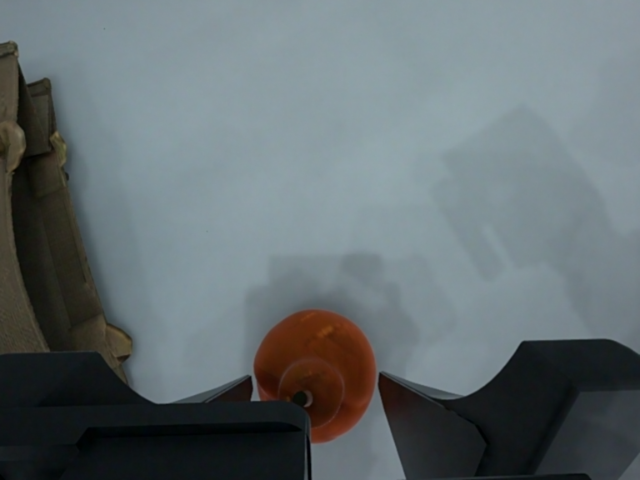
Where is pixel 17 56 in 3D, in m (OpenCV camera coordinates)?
(-0.259, -0.157, 0.219)

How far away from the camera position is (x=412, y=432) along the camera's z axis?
0.101 meters

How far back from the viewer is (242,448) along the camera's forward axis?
1.30 inches

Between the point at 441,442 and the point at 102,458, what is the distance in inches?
3.46

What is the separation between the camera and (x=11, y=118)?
0.196 meters

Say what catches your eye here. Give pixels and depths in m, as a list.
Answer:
- orange fruit (327, 352): 0.150 m

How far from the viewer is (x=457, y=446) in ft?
0.234

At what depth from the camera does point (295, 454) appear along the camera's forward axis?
3.2 cm

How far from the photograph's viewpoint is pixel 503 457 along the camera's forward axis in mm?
56

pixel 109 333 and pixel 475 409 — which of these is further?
pixel 109 333

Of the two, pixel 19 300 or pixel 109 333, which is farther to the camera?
pixel 109 333

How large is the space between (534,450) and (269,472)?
0.167ft

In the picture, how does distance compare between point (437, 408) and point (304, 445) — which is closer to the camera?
point (304, 445)

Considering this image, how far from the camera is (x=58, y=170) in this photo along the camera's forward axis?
225 mm

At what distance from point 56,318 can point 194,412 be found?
260mm

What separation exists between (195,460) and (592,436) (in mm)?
66

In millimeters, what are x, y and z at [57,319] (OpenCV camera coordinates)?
(-210, 64, 205)

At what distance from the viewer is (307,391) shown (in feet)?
0.420
